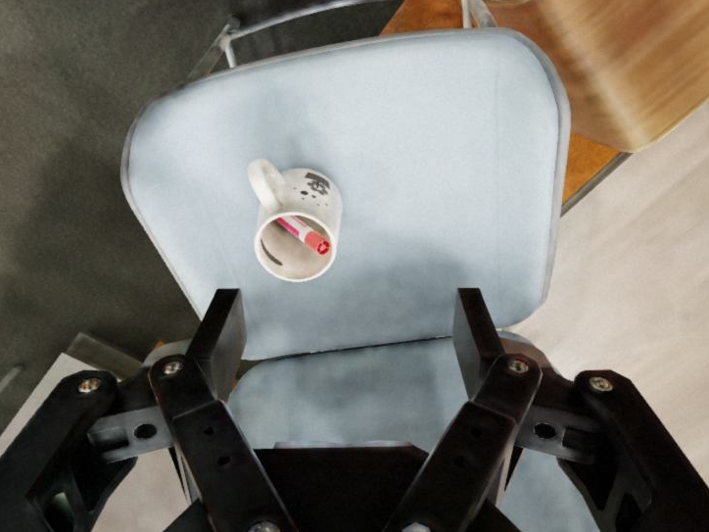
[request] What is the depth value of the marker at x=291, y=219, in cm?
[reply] 57.4cm
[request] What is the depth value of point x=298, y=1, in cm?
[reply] 105.1cm
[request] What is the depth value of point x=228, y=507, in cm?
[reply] 8.9cm
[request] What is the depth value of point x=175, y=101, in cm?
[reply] 56.6cm
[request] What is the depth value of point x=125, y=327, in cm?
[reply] 154.6cm
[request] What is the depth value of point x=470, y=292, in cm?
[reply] 16.4cm
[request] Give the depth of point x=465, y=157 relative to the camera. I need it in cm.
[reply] 58.1cm
